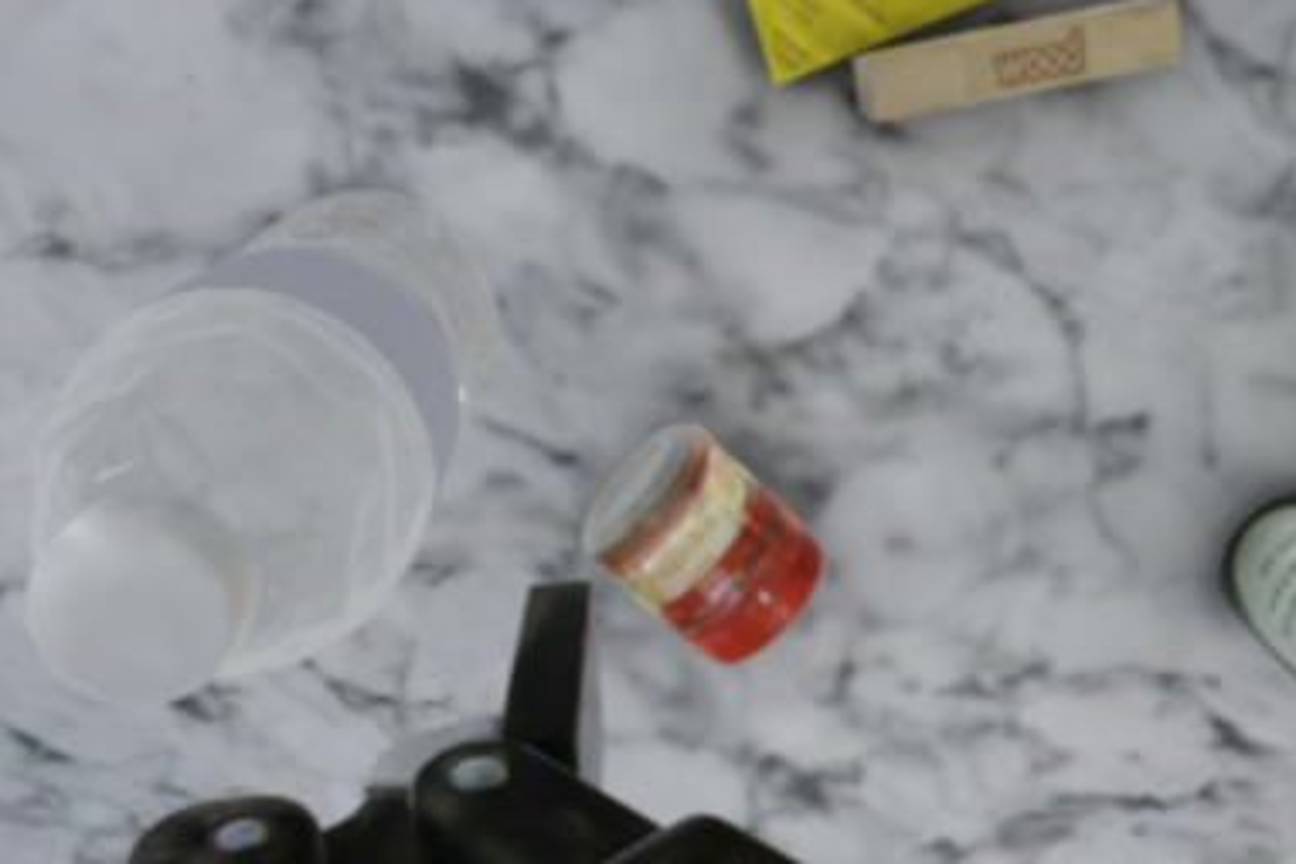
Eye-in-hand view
the wooden block at (875, 76), width
Tell me briefly. Something like 0.6 inches.
From this vantage point, how far off is the small jar at (699, 545)? Tell me briefly. Approximately 13.4 inches.
Which is at a greater distance from the camera, the wooden block at (875, 76) or the clear plastic water bottle at (294, 406)? Answer in a sentence. The wooden block, it's more distant.
Where along the depth axis is the yellow packet at (797, 45), counting from the camera? Tell me briefly. Around 13.1 inches.
